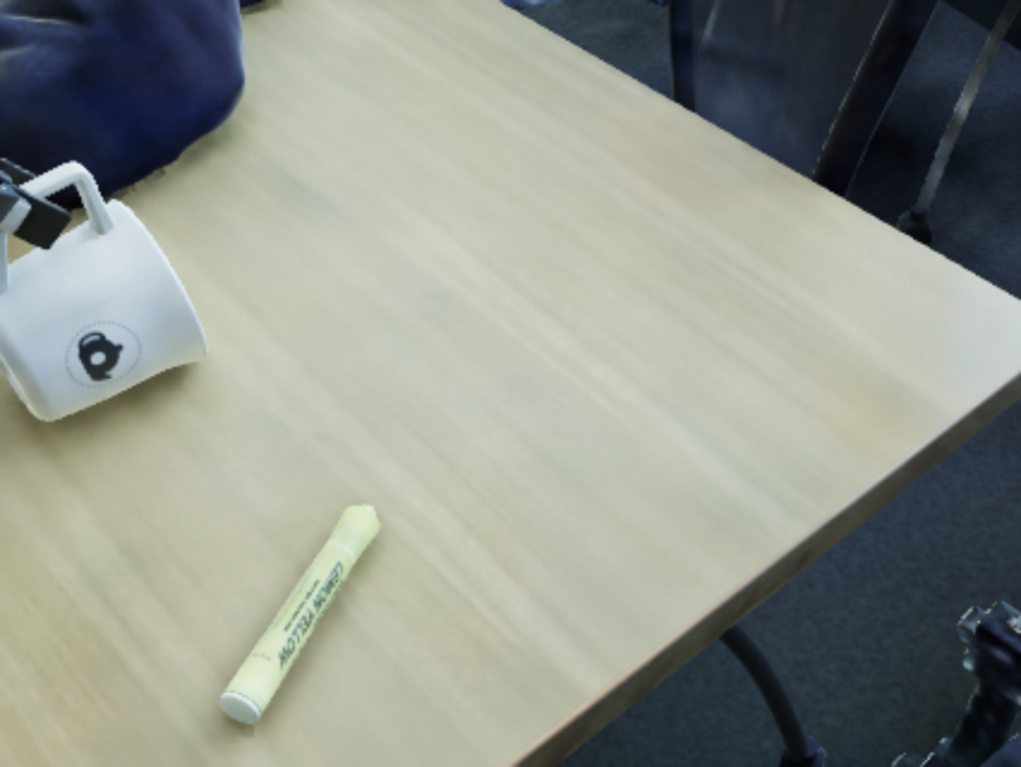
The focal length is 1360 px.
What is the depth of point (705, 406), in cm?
73.6
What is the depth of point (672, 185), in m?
0.887
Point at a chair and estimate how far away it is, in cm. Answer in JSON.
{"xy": [921, 233], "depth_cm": 203.0}
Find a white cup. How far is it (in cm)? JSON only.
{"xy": [113, 284], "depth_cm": 67.5}
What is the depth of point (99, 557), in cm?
64.6
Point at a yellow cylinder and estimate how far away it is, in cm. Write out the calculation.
Position in the image: (322, 583)
Opposite edges: (233, 718), (338, 549)
Size in the image = √((338 - 233)² + (718 - 549)²) = 199 px
Actual size ≈ 9.0 cm
Distance = focal length × actual size / size in the image = 1360 × 9.0 / 199 = 61.5 cm
